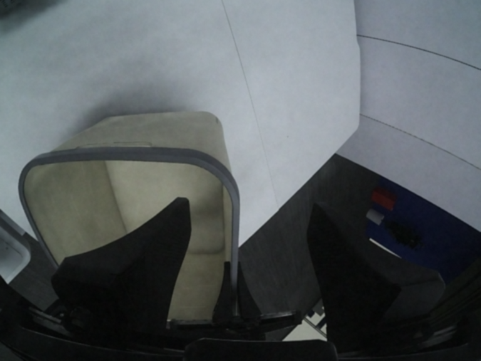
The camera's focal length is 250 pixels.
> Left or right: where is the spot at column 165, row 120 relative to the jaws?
Left, no doubt.
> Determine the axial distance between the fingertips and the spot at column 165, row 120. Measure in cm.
Estimated 21.6 cm.
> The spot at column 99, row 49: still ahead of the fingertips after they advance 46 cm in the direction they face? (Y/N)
N
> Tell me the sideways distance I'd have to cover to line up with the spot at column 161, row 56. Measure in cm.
From here, 16.2 cm to the left.
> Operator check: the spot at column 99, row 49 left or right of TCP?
Looks like left.
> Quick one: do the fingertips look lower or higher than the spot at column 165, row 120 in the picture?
The fingertips are lower in the picture.
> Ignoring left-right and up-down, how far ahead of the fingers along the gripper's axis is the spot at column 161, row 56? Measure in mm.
345 mm more.
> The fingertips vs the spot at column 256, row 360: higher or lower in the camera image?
The fingertips are higher in the camera image.
